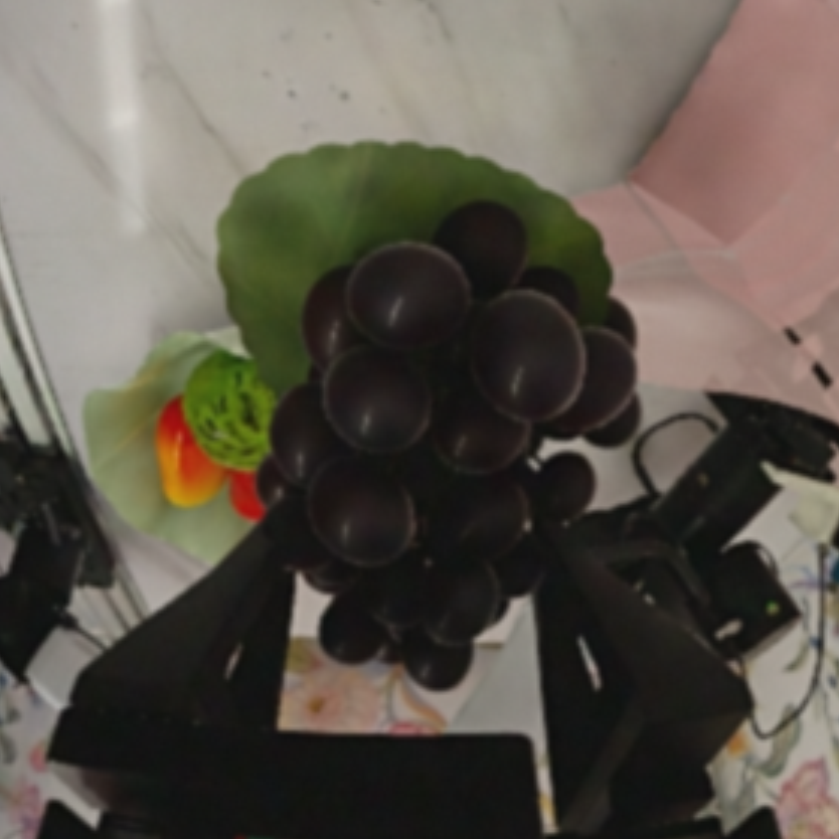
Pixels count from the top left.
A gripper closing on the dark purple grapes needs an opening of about 7 centimetres.
